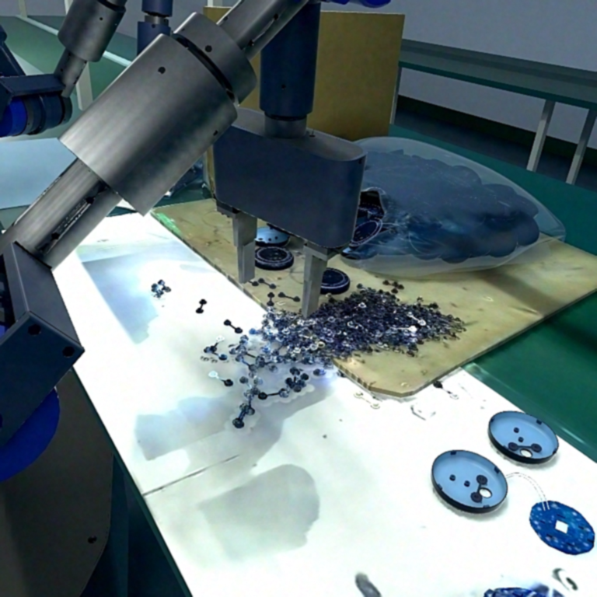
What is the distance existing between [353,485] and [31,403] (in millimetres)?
309

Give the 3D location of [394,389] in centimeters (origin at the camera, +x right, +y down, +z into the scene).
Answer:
(10.3, 9.8, 58.9)

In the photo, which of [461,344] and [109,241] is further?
[109,241]

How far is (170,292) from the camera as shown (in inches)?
29.44

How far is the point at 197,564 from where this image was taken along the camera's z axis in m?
0.408

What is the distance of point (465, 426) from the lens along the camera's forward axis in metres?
0.556

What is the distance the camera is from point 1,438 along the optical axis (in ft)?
0.828

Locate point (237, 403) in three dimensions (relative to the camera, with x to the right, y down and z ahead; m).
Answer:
(-0.063, 0.109, 0.564)

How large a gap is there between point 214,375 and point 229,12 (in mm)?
364

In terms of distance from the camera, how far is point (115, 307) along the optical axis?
70.7cm

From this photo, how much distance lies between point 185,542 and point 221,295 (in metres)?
0.381

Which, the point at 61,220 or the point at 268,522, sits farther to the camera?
the point at 268,522

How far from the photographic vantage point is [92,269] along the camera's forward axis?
2.594ft

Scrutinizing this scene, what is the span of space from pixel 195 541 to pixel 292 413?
0.546 feet

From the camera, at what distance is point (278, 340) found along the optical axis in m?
0.651

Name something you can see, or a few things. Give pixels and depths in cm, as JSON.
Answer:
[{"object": "blue circuit board", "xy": [577, 539], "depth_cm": 44.6}, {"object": "round pale blue cover", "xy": [456, 490], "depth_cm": 48.1}]

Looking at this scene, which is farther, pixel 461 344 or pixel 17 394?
pixel 461 344

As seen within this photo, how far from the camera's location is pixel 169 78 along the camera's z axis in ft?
1.090
